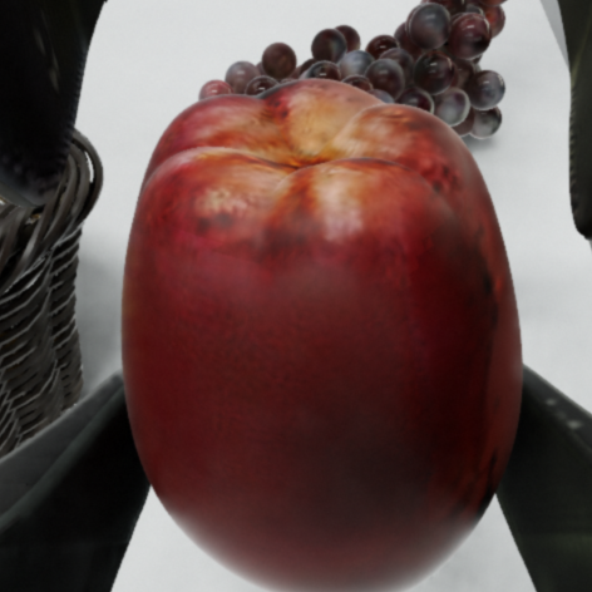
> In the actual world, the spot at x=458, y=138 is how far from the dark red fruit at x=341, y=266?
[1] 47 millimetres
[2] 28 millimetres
[2] 28 millimetres
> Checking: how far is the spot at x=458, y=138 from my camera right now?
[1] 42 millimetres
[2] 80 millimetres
[2] 80 millimetres
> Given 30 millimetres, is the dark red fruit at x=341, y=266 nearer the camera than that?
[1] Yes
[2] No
[2] No
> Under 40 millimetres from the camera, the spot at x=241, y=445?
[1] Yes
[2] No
[2] No
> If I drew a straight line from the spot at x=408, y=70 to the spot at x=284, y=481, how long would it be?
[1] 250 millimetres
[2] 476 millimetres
[1] 250 millimetres
